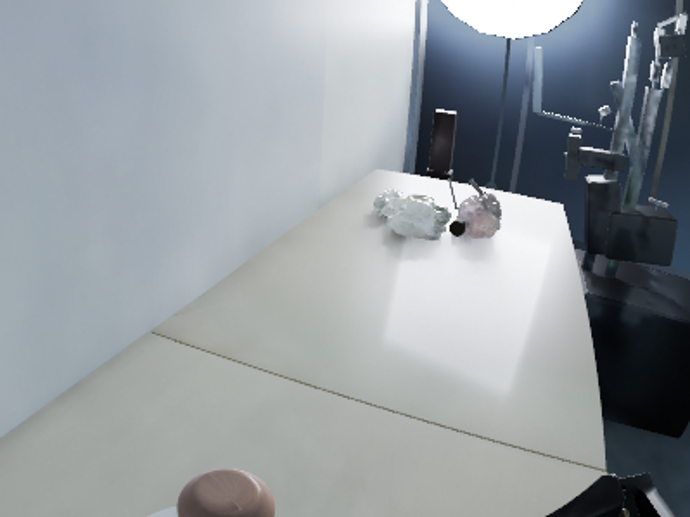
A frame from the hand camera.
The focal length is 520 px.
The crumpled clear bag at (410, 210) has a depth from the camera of 122 cm.
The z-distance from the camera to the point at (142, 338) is 73 cm.
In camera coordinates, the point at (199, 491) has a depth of 12 cm.
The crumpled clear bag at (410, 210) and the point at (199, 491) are 113 cm apart.
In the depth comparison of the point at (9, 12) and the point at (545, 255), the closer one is the point at (9, 12).
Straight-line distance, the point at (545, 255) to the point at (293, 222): 63 cm.
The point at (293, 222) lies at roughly 122 cm from the camera.
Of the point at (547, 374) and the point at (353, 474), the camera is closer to the point at (353, 474).
